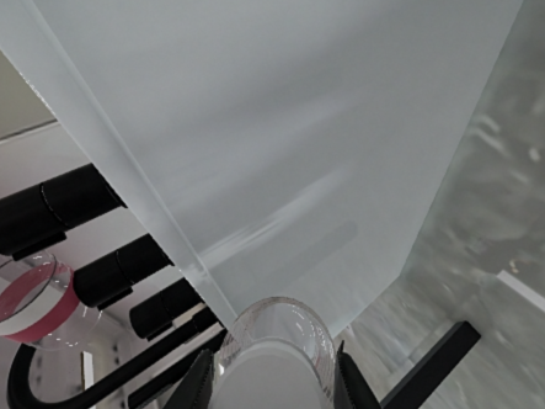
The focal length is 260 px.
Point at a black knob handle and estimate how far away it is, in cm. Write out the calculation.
Pixel: (149, 322)
Opposite edges: (141, 302), (161, 333)
Size in the image = √((161 − 141)² + (333 − 302)²) = 37 px
Actual size ≈ 4.7 cm
Depth = focal length × actual size ÷ size in the image = 260 × 4.7 ÷ 37 = 33.0 cm
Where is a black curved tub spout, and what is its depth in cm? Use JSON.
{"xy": [110, 383], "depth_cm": 35.2}
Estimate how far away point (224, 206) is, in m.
0.259
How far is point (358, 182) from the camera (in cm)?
39.0
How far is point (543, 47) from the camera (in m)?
0.377
